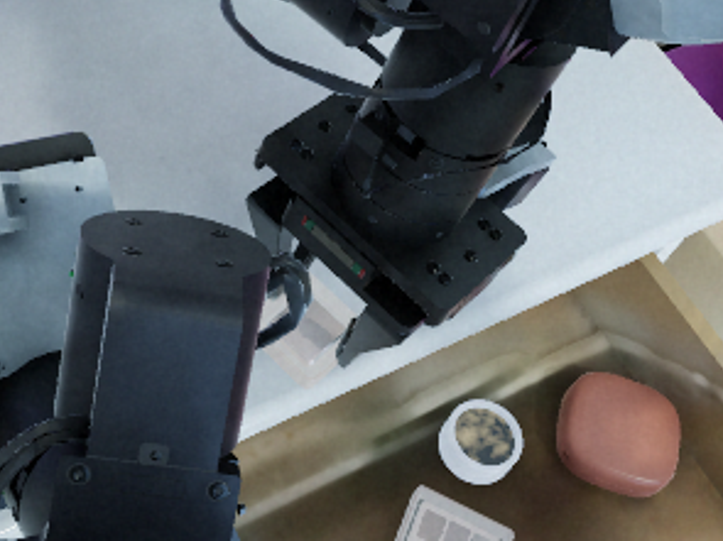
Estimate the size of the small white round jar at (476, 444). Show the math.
True size: about 4.9 cm
Edge pixels: (451, 471), (509, 412)
Apparent size = sqrt((509 - 451)^2 + (471 - 412)^2) = 83 px
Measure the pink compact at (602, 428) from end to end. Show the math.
True size: about 7.1 cm
Edge pixels: (558, 414), (678, 454)
Apparent size = sqrt((678 - 558)^2 + (454 - 414)^2) = 126 px
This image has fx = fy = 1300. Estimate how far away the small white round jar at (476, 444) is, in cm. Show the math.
Distance from the camera = focal length * true size / apparent size = 1300 * 4.9 / 83 = 76.7 cm
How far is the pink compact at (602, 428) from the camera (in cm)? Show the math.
Distance from the camera = focal length * true size / apparent size = 1300 * 7.1 / 126 = 73.3 cm
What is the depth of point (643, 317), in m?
0.80
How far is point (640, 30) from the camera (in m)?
0.38
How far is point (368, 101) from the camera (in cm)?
49.9
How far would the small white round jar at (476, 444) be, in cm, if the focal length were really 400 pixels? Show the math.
Distance from the camera = focal length * true size / apparent size = 400 * 4.9 / 83 = 23.6 cm
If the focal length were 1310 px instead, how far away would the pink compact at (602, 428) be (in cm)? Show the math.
Distance from the camera = focal length * true size / apparent size = 1310 * 7.1 / 126 = 73.8 cm
